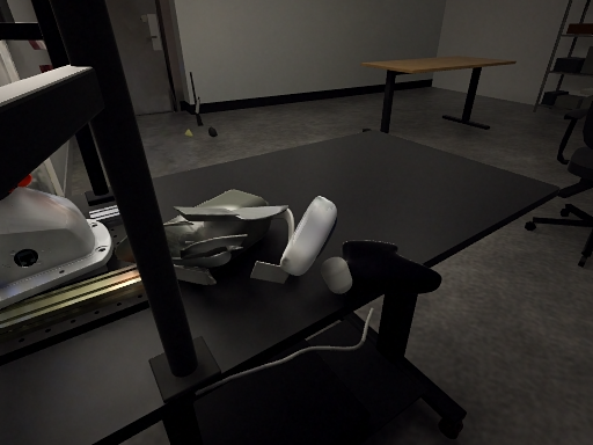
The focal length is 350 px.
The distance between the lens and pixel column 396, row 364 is 47.0 inches.
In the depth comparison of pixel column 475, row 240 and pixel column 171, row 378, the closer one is pixel column 171, row 378.
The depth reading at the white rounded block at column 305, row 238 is 15.7 inches.
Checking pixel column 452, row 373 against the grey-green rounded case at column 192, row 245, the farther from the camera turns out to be pixel column 452, row 373.
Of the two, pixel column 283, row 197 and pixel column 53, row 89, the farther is pixel column 283, row 197.
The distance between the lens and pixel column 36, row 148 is 5.0 inches.
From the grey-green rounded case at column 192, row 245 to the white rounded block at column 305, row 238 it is 5.0 inches.
